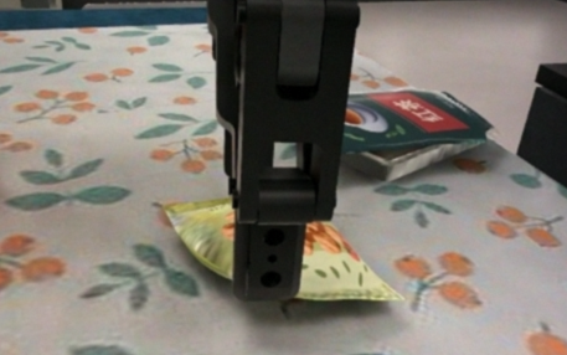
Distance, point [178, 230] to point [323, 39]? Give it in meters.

Roughly 0.215 m

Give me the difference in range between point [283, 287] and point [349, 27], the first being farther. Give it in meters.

Roughly 0.056 m

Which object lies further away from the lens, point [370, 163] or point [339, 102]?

Point [370, 163]

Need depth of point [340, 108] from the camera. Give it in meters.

Roughly 0.134 m

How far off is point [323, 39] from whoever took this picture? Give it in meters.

Roughly 0.126 m

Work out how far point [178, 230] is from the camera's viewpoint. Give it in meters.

Roughly 0.322 m

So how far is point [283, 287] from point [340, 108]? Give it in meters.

Roughly 0.070 m

